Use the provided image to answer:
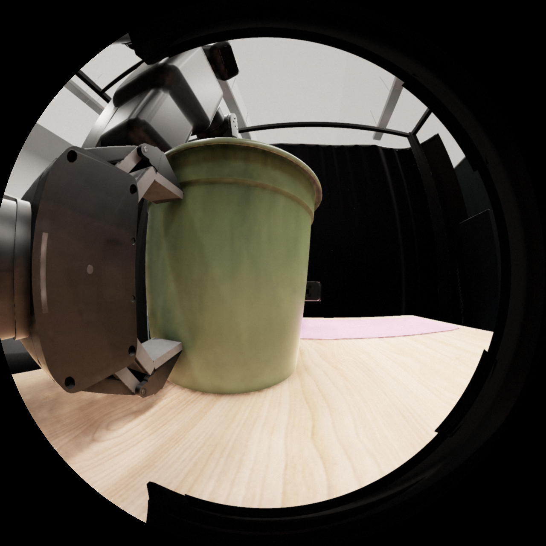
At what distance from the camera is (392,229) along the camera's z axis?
55.65 inches

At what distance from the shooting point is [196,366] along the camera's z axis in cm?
12.6

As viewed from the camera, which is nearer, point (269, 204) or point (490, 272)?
point (269, 204)

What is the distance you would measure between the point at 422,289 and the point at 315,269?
1.013 metres

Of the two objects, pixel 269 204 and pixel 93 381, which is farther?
pixel 269 204

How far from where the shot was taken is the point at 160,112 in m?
0.239

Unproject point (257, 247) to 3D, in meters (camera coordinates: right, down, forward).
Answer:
(-0.011, -0.018, 0.137)

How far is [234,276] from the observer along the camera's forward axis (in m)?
0.131

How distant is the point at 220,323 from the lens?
0.422 ft

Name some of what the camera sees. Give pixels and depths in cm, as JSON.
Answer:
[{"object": "pink rectangular sheet", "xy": [382, 328], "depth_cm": 36.0}, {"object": "green plastic bin", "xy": [243, 217], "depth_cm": 13.3}]

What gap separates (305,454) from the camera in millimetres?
66

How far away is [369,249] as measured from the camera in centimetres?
149.1

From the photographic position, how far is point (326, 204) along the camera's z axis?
5.248 feet

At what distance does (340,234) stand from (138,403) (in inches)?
65.12

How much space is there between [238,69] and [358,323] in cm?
81.9

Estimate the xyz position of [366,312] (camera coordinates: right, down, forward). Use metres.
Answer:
(0.784, 0.335, 1.474)

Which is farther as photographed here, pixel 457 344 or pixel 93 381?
pixel 457 344

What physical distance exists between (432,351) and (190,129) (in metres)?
0.638
